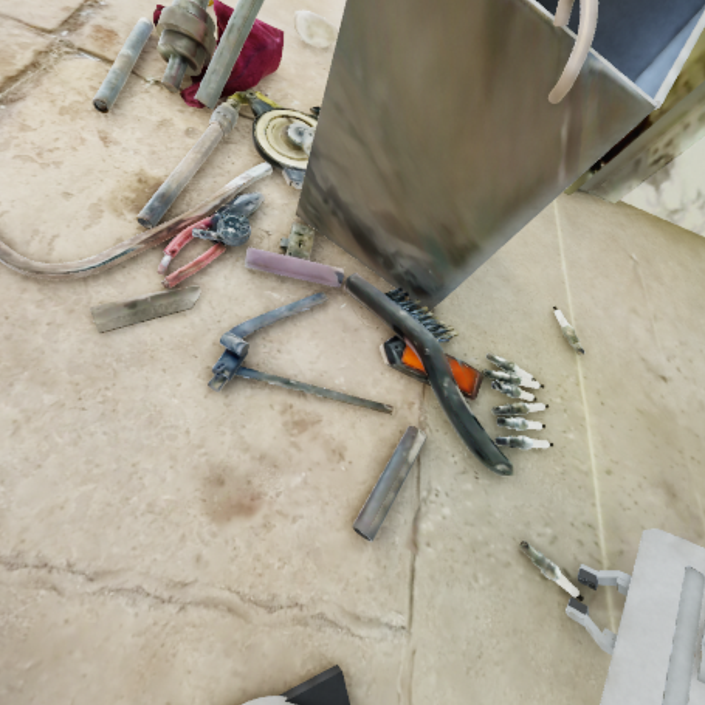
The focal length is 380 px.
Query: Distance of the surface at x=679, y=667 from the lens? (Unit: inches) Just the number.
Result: 15.2
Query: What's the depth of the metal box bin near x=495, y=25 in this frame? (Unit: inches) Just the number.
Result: 9.3
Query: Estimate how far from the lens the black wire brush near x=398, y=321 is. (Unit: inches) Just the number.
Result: 19.0
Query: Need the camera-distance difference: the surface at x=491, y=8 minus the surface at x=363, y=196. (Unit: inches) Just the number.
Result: -7.8
